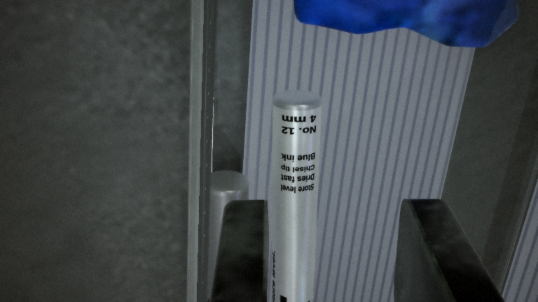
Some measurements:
(1) distance from fingertips to the silver marker at pixel (295, 189)? [m] Format: JSON
Solution: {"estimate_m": 0.053}
(2) Work out how much the end effector should move sideways and vertically to point at the surface at (118, 55). [m] Format: JSON Use signs: + is right and down.
Solution: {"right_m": -0.051, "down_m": -0.017}
(3) Would the surface at (118, 55) remain out ahead of the end effector after it moves 0.11 metres forward? Format: JSON
Solution: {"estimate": false}
(4) Along the direction of approach, how far does the surface at (50, 165) lie ahead of the tips? [m] Format: JSON
Solution: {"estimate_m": 0.062}
(5) How far is the fingertip position from the surface at (81, 187)? [m] Format: JSON
Solution: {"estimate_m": 0.093}
(6) how much to nudge the hand left or right for the surface at (50, 165)
[m] Format: JSON Use signs: + is right.
Solution: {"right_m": -0.072}
